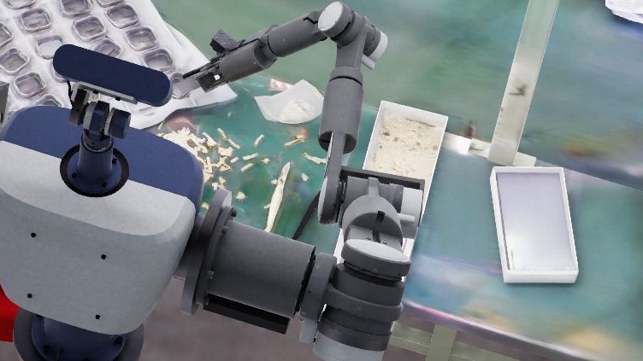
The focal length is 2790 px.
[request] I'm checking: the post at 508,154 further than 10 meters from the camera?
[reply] no
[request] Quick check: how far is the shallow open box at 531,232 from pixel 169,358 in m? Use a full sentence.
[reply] A string stretched from the shallow open box at 531,232 to pixel 169,358 would measure 0.95 meters.
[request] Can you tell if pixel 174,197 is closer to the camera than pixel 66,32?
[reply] yes
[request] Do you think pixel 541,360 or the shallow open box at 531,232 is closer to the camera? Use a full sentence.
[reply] Pixel 541,360 and the shallow open box at 531,232 differ in depth, and the closer of them is the shallow open box at 531,232.
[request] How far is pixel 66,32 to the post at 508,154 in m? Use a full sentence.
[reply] distance from pixel 66,32 to the post at 508,154 is roughly 0.75 meters
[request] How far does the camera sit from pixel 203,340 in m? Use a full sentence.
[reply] Pixel 203,340 sits 5.15 meters from the camera.
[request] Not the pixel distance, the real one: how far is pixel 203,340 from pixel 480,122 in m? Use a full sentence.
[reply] As the crow flies, pixel 203,340 to pixel 480,122 is 0.83 meters.
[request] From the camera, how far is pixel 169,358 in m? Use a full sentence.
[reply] From the viewpoint of this photo, pixel 169,358 is 5.12 meters away.
